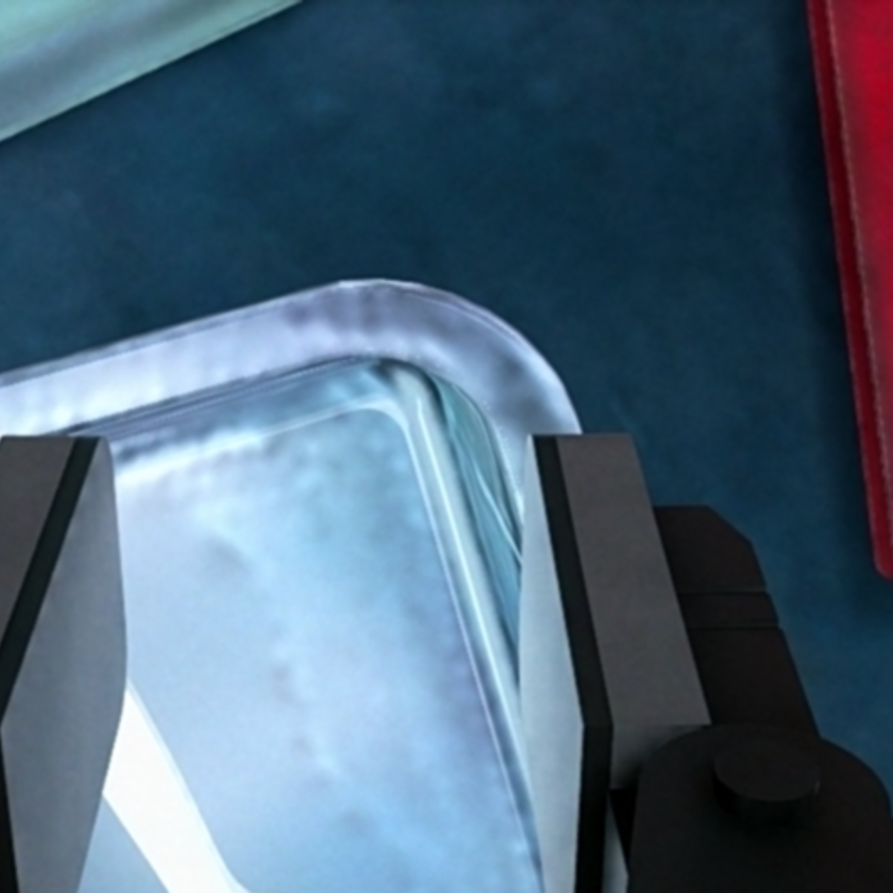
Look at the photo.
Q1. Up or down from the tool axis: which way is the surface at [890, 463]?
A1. To aim directly at the surface at [890, 463], the end effector must shift, in its own frame, down.

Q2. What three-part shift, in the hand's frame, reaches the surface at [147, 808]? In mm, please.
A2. The move that takes the tool tip to the surface at [147, 808], in its own frame, is 24 mm to the left, 73 mm down and 74 mm forward.

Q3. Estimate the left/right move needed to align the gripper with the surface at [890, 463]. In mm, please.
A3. In the left-right direction, the surface at [890, 463] is displaced from the claw by 66 mm to the right.

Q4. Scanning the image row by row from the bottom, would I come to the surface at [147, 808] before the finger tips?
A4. Yes.

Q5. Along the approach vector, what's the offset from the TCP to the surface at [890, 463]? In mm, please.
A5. The gripper's remaining advance to be level with the surface at [890, 463] is 102 mm.

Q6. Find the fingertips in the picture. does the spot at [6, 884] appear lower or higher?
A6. In the picture, the spot at [6, 884] appears lower than the fingertips.

